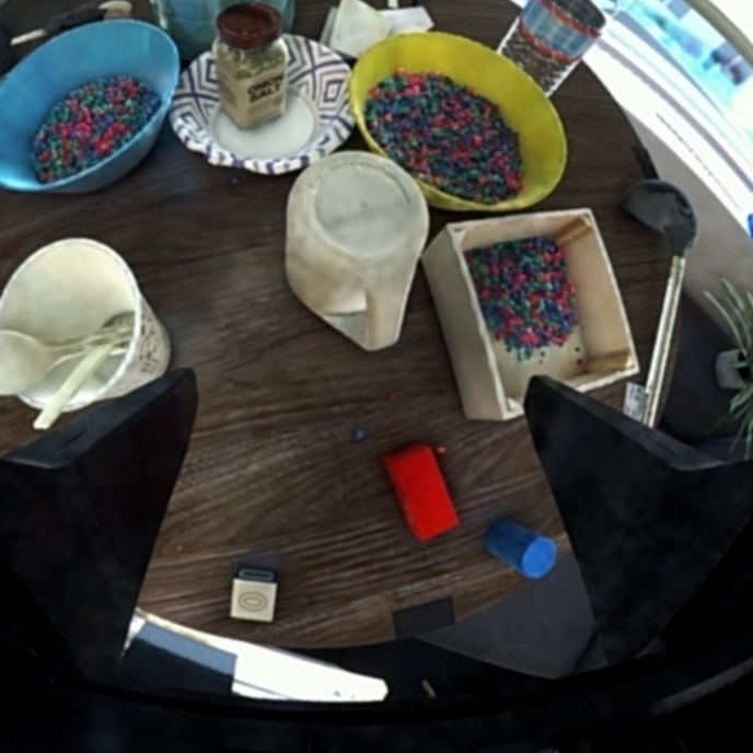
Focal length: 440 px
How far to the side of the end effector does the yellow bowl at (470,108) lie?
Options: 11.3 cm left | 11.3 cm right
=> 11.3 cm right
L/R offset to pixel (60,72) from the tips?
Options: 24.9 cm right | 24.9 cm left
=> 24.9 cm left
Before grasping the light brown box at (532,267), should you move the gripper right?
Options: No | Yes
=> Yes
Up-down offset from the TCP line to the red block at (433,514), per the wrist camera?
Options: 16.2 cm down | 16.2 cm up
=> 16.2 cm down
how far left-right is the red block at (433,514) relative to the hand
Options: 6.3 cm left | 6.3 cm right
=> 6.3 cm right
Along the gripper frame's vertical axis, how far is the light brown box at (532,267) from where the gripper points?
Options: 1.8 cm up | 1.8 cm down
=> 1.8 cm down
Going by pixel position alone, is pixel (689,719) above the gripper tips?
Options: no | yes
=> no
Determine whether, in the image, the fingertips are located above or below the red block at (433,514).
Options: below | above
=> above
